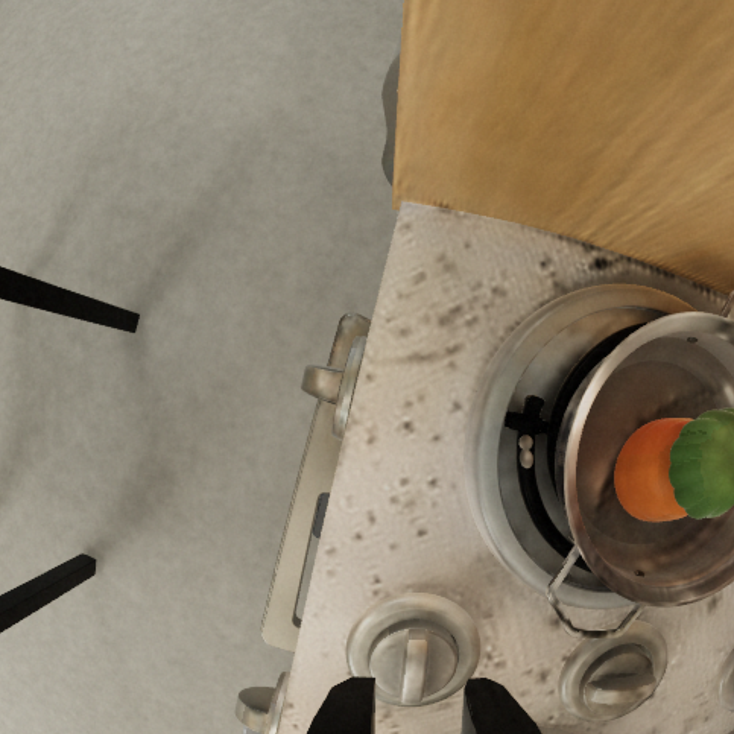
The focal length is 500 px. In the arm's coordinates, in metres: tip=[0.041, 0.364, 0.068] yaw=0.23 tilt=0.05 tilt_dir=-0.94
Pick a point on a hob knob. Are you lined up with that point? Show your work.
Hob knob: pixel (424, 657)
Where the gripper would land: (412, 670)
Error right in the image ≈ 0.005 m
Error up in the image ≈ 0.005 m
Image right, in the arm's axes = (cos(yaw), sin(yaw)) = (cos(0.23), sin(0.23)) = (0.974, 0.228)
Image up, in the arm's axes = (-sin(yaw), cos(yaw)) = (-0.228, 0.974)
Move = error right × image right + error up × image up = 0.005 × (0.974, 0.228) + 0.005 × (-0.228, 0.974) = (0.004, 0.006) m
New position = tip + move = (0.041, 0.364) + (0.004, 0.006) = (0.045, 0.370) m
Length of the move = √(0.004² + 0.006²) = 0.007 m
Lined up (within 0.02 m)? 0.007 < 0.02, so yes
